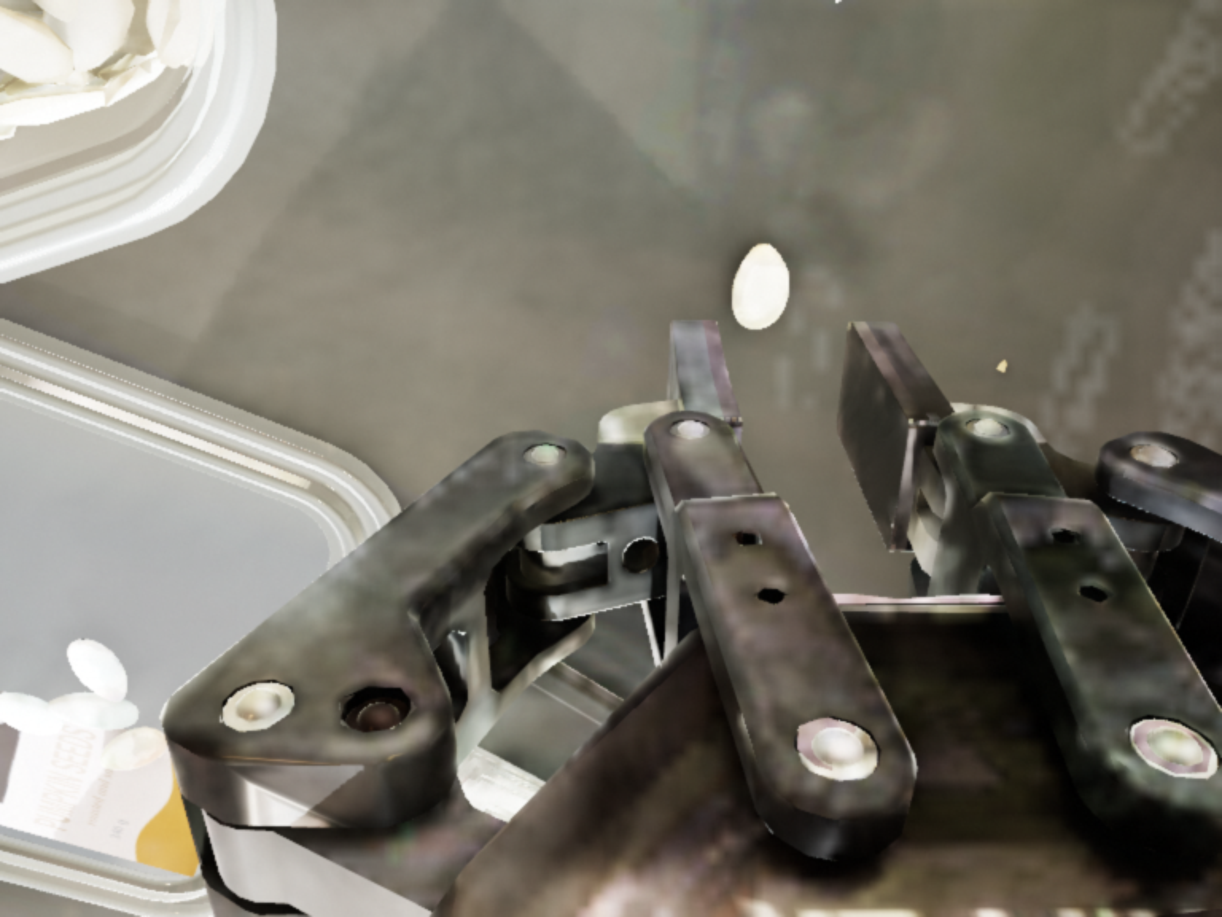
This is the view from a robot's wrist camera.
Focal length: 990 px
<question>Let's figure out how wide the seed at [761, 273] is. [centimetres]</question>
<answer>The estimated width of the seed at [761, 273] is 1.2 cm.</answer>
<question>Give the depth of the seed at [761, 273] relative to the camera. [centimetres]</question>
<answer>Measured from the camera, the seed at [761, 273] is 20.7 cm away.</answer>
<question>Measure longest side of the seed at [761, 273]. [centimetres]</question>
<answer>Lengthwise, the seed at [761, 273] comes in at around 1.8 cm.</answer>
